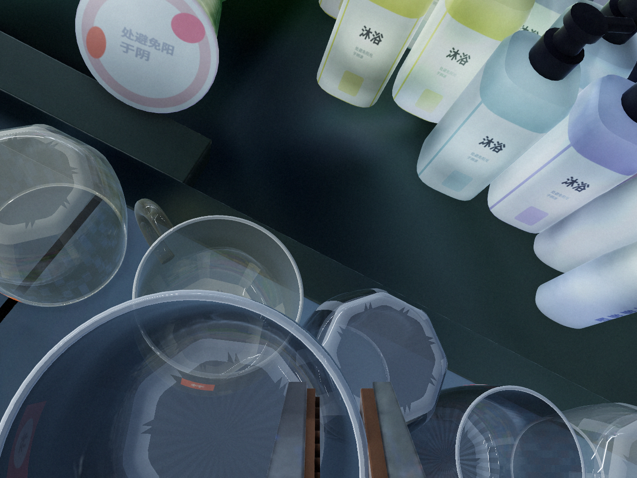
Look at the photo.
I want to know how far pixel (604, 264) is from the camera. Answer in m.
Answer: Approximately 0.372 m.
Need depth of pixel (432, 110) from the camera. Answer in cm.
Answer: Approximately 47.6 cm.
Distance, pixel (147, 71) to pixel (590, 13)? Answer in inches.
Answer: Approximately 11.4 in.
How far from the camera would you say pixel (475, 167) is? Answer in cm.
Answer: Approximately 41.8 cm.
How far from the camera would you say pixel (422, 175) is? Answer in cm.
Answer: Approximately 45.7 cm.
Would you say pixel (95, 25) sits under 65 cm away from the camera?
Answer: Yes.
